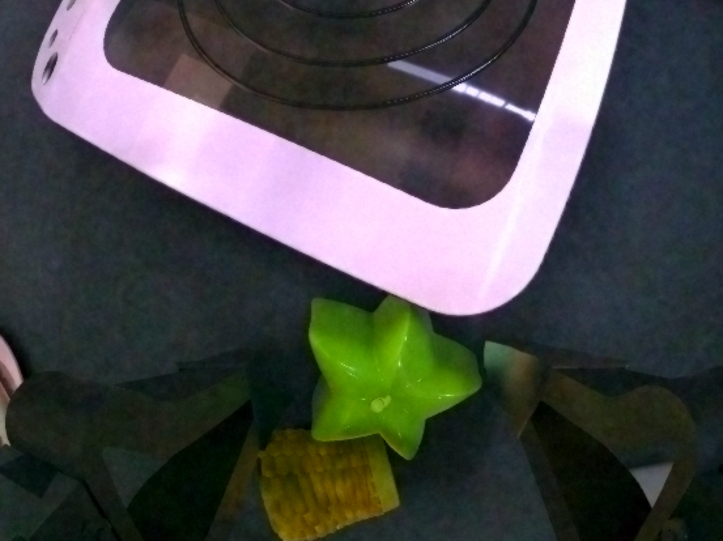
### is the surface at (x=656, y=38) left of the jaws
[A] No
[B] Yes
[A] No

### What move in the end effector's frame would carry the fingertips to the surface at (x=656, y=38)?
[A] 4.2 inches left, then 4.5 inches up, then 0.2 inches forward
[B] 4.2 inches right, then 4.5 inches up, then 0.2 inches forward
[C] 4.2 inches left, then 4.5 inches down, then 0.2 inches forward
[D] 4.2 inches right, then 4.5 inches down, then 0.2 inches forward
[B] 4.2 inches right, then 4.5 inches up, then 0.2 inches forward

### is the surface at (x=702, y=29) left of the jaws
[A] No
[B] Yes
[A] No

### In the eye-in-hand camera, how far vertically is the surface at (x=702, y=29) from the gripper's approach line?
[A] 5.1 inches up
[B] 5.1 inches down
[A] 5.1 inches up

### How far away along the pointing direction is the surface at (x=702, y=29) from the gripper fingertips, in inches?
0.3 inches

